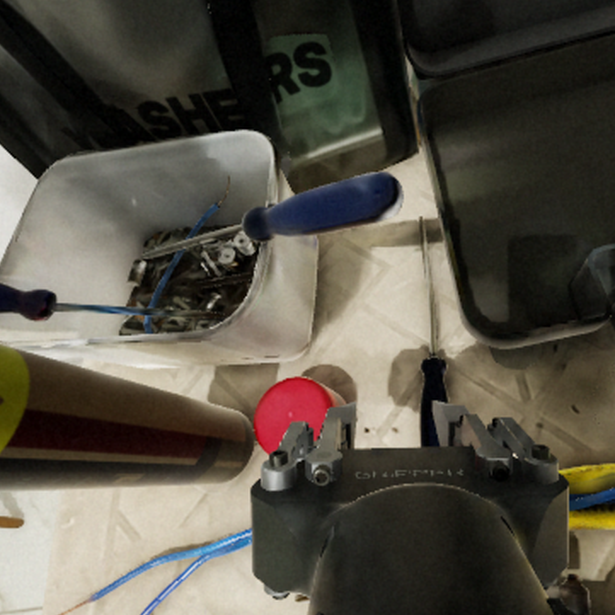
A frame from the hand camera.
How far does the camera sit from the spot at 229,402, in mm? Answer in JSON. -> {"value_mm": 333}
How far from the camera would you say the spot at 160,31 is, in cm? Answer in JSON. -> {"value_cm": 25.3}
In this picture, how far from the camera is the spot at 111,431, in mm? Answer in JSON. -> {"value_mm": 198}
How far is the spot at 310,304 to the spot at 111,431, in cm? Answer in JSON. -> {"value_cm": 16.3}
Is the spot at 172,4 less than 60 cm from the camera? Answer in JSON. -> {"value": true}
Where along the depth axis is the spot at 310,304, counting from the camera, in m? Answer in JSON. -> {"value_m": 0.322}
